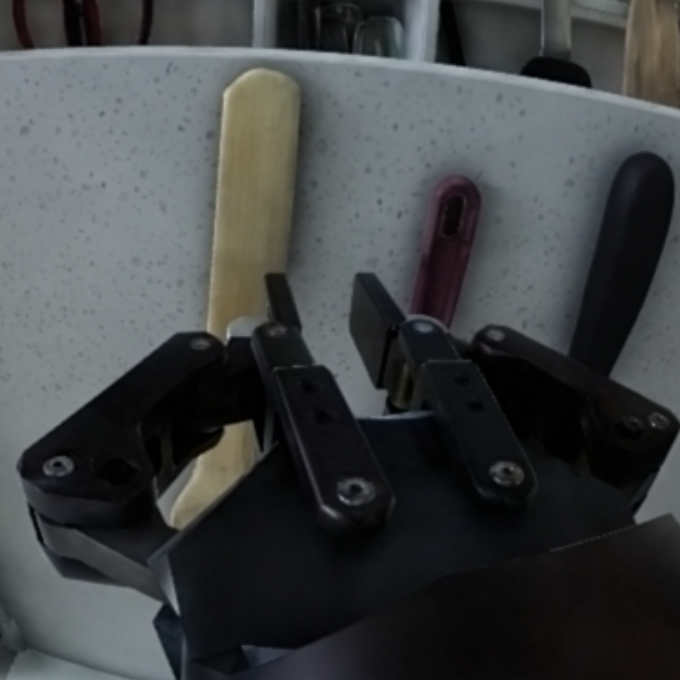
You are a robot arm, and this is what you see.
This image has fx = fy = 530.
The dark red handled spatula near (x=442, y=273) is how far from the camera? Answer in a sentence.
The distance from the camera to the dark red handled spatula near (x=442, y=273) comes out to 204 millimeters.

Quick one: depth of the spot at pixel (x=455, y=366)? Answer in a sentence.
The distance between the lens and the spot at pixel (x=455, y=366) is 111 millimeters.

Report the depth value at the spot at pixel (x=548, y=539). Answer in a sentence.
The spot at pixel (x=548, y=539) lies at roughly 77 millimeters from the camera.

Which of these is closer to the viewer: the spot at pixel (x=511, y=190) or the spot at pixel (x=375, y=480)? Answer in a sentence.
Between the spot at pixel (x=511, y=190) and the spot at pixel (x=375, y=480), the one closer to the camera is the spot at pixel (x=375, y=480).

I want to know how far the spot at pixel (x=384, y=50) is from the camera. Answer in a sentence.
Looking through the camera, the spot at pixel (x=384, y=50) is about 283 millimeters away.

